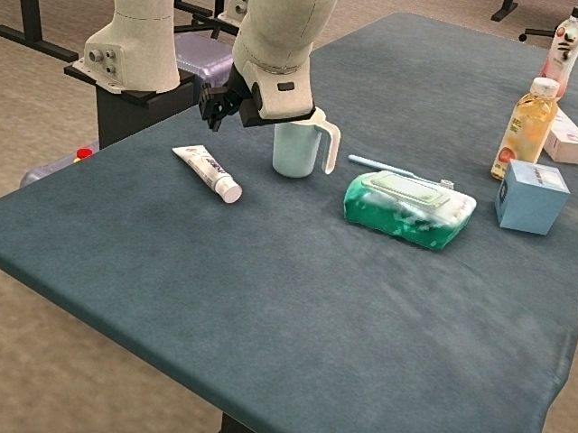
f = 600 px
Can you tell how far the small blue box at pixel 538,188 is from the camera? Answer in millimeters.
About 898 mm from the camera.
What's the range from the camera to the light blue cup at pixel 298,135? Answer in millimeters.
935 mm from the camera.
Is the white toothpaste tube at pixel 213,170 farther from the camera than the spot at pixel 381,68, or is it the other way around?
The spot at pixel 381,68, by depth.
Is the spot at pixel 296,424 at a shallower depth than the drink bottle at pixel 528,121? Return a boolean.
true
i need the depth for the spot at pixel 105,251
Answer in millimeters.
Approximately 776 mm.
